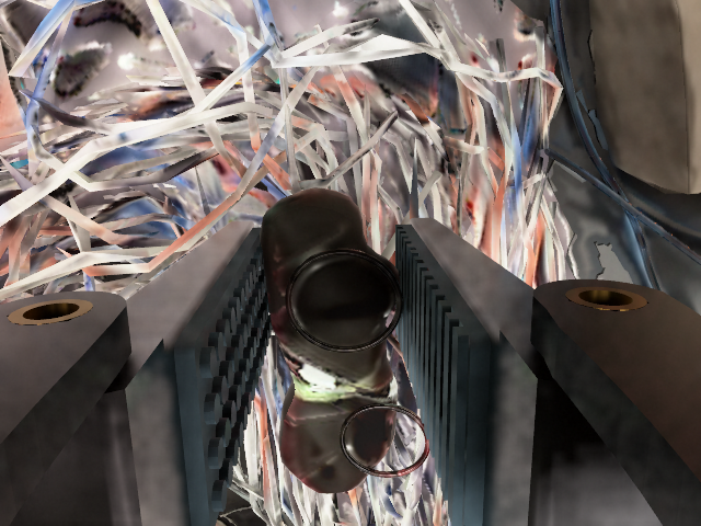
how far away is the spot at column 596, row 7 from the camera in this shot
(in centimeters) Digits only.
16.4

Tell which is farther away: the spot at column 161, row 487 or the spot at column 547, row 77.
spot at column 547, row 77

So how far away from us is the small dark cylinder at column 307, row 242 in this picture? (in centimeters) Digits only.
9.9

